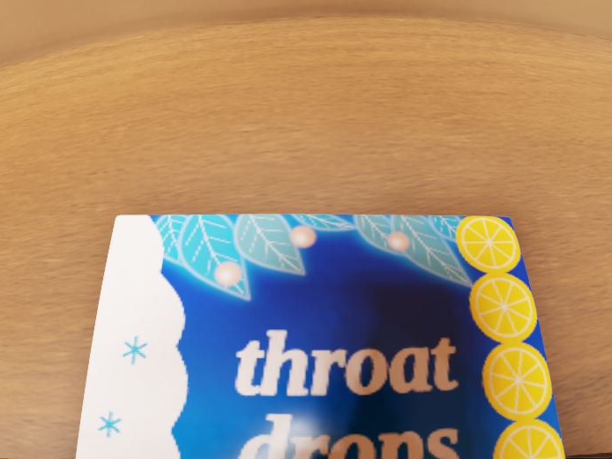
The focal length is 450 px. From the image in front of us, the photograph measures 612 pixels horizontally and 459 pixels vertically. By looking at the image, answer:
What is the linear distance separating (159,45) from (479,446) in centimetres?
18.0

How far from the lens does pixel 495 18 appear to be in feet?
0.63

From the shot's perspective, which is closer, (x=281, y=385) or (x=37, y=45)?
(x=281, y=385)

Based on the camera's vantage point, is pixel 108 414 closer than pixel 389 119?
Yes

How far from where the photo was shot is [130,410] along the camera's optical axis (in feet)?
0.20

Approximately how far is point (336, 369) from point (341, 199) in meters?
0.06

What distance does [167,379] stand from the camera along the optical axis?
6.6 cm

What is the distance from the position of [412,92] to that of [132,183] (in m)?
0.10

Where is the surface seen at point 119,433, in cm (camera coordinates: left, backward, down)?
(2.9, -6.0, 3.1)

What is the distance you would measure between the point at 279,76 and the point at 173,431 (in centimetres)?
12.9

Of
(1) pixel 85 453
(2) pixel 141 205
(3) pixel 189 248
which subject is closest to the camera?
(1) pixel 85 453

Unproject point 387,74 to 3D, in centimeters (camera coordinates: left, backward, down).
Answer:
(-3.0, -15.9, -5.8)

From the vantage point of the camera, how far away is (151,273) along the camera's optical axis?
77 mm

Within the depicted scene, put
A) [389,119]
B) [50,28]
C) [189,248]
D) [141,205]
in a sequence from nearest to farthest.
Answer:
[189,248], [141,205], [389,119], [50,28]

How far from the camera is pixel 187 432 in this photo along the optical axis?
0.200 feet

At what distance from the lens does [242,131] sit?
0.14m

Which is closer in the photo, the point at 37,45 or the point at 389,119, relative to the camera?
the point at 389,119

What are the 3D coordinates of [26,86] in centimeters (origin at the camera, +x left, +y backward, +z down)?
(11.8, -15.9, -6.3)

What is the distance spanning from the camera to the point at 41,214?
0.12 metres

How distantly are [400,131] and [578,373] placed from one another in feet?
0.29

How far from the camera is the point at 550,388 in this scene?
0.07 meters

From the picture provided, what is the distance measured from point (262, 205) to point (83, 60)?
116mm

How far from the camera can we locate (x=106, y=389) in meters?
0.06
